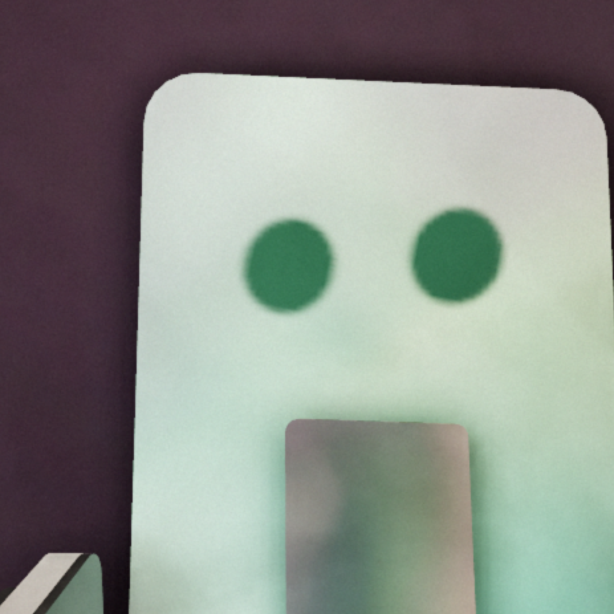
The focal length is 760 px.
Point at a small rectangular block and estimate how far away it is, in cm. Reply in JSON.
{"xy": [411, 597], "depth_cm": 11.9}
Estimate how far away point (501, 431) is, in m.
0.127
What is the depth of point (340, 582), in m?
0.119
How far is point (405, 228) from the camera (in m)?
0.132
